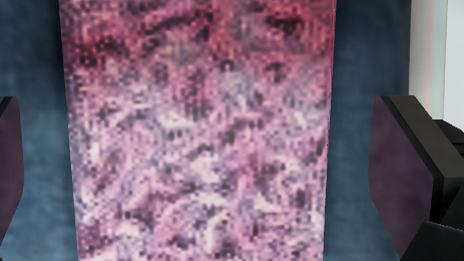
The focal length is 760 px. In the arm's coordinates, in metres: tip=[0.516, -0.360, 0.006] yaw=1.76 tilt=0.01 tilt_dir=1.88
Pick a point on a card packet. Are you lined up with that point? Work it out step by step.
Card packet: at (186, 170)
Where the gripper would land: (193, 106)
Gap right in the image ≈ -0.002 m
Gap up in the image ≈ -0.016 m
Image right, in the arm's axes = (cos(yaw), sin(yaw)) = (cos(1.76), sin(1.76)) = (-0.188, 0.982)
Image up, in the arm's axes = (-sin(yaw), cos(yaw)) = (-0.982, -0.188)
Move = gap right × image right + gap up × image up = -0.002 × (-0.188, 0.982) + (-0.016) × (-0.982, -0.188) = (0.016, 0.001) m
Goal = tip + move = (0.516, -0.360) + (0.016, 0.001) = (0.532, -0.359) m
Length of the move = √(0.016² + 0.001²) = 0.016 m
Lined up (within 0.02 m)? 0.016 < 0.02, so yes
